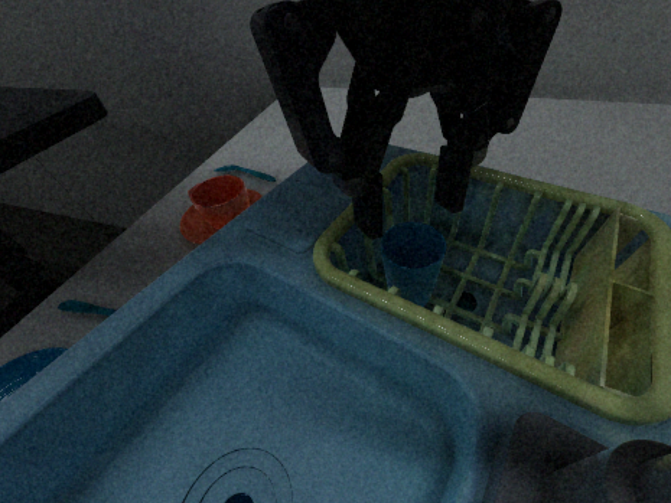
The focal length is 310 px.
> How far is the spot at pixel column 386, row 52 from me, looking through this camera?
The distance between the lens and the spot at pixel column 386, row 52 is 11.6 cm.
> What's the distance from my viewpoint to the blue cup @ column 411, row 274?
The image puts the blue cup @ column 411, row 274 at a depth of 17.8 cm.
> Tell me the distance from the camera to the yellow dish rack @ column 639, row 376.
Seen from the camera, the yellow dish rack @ column 639, row 376 lies at a depth of 12.6 cm.
